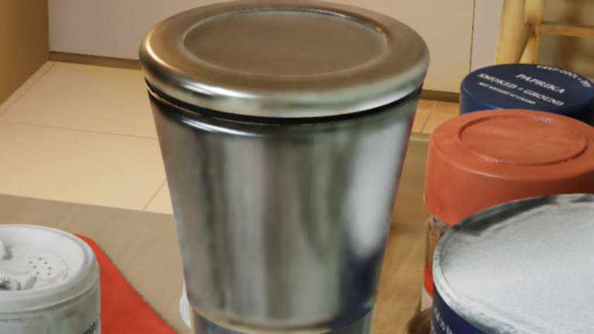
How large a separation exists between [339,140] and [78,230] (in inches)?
16.18

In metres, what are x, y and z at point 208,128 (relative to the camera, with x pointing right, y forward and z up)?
(-0.019, 0.414, 0.008)

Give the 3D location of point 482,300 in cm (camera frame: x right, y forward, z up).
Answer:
(4.1, 43.4, -3.0)

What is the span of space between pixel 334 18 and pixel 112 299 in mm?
317

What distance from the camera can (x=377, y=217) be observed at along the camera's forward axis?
0.435 metres

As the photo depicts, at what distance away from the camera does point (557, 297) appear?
0.436m

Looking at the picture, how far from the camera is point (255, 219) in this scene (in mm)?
423

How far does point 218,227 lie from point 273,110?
35mm

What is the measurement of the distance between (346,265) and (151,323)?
0.984ft

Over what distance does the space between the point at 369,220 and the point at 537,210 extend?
2.49 inches

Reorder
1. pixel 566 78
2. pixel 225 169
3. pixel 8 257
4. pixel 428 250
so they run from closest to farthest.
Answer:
pixel 225 169 < pixel 8 257 < pixel 428 250 < pixel 566 78

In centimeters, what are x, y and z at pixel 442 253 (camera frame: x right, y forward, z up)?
(3.4, 45.5, -2.0)

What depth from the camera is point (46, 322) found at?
0.516 metres

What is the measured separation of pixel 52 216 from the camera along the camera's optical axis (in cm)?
82.3

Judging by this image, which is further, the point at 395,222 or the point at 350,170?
the point at 395,222

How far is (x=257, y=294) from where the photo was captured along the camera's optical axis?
1.422ft

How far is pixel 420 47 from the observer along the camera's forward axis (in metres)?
0.433

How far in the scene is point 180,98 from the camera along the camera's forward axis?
0.415m

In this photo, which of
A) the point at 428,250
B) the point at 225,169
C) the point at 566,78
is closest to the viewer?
the point at 225,169

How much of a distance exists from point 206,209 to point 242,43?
0.126 ft

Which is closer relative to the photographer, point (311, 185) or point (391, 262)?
point (311, 185)

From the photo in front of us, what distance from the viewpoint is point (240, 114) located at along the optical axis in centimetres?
40.8

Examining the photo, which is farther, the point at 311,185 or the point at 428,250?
the point at 428,250
